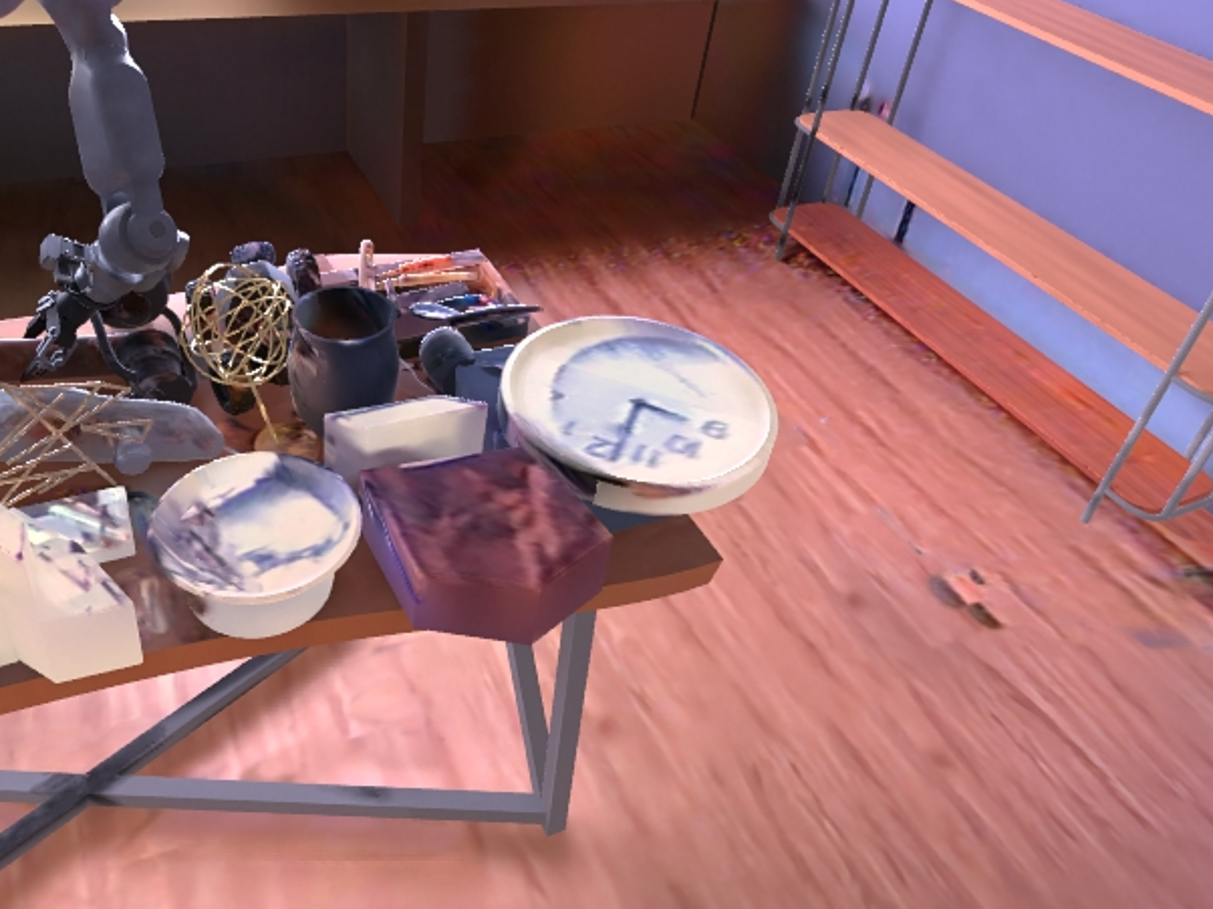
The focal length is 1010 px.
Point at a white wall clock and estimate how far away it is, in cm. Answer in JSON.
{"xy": [625, 400], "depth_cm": 139.3}
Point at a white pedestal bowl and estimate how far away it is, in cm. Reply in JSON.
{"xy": [234, 523], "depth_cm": 118.0}
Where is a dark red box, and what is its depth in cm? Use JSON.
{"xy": [510, 581], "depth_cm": 112.2}
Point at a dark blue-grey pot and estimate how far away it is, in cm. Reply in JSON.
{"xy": [371, 341], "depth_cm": 132.1}
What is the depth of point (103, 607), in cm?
102.7
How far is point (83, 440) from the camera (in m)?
1.284
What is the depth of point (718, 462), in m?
1.306
